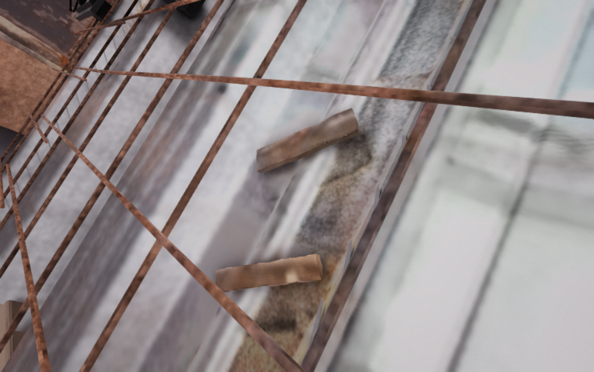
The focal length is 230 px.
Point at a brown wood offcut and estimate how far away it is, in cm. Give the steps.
Position in the image: (343, 129)
Opposite edges: (256, 161), (357, 120)
Size in pixels = √((357 − 256)² + (161 − 120)²) = 109 px
Physical size ≈ 10.9 cm
Distance from the camera = focal length × physical size ÷ size in pixels = 230 × 10.9 ÷ 109 = 23.0 cm
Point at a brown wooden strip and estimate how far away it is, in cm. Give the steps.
Position in the image: (302, 271)
Opposite edges: (267, 262), (270, 285)
Size in pixels = √((270 − 267)² + (285 − 262)²) = 23 px
Physical size ≈ 1.8 cm
Distance from the camera = focal length × physical size ÷ size in pixels = 230 × 1.8 ÷ 23 = 18.0 cm
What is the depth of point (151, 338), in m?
0.244
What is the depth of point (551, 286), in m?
0.093
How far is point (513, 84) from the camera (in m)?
0.125
